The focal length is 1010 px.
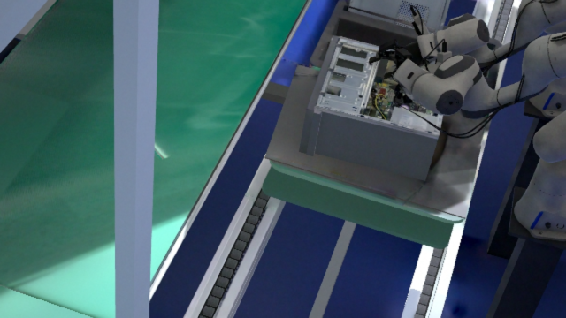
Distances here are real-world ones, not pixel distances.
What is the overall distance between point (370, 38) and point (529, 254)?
0.925 metres

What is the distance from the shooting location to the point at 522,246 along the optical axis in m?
3.033

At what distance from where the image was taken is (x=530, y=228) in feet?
9.654

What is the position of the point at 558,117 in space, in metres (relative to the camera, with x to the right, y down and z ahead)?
(0.737, -0.110, 2.709)

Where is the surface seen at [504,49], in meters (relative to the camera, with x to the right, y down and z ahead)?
(0.640, -0.318, 2.923)

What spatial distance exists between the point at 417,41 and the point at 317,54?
17.15 inches

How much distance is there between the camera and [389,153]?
2876mm

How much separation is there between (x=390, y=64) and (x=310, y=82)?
0.846 ft

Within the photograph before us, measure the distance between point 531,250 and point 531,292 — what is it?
188mm

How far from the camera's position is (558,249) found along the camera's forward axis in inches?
117.80

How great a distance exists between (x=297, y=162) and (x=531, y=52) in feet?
2.479

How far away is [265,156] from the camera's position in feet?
9.557

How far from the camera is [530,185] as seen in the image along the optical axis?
291.9 centimetres

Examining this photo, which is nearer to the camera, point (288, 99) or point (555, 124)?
point (555, 124)

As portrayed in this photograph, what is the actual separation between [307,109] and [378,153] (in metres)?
0.245

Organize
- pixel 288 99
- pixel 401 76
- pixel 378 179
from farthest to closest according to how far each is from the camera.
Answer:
1. pixel 288 99
2. pixel 378 179
3. pixel 401 76

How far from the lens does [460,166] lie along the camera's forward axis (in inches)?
117.10

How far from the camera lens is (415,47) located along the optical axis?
2.943 m

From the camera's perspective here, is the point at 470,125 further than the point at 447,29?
Yes

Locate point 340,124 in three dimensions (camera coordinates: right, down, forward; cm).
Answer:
(16.3, -9.8, 284.7)

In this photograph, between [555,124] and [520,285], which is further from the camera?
[520,285]

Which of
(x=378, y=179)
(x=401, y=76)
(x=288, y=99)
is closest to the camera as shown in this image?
(x=401, y=76)

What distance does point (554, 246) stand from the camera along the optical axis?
2927mm
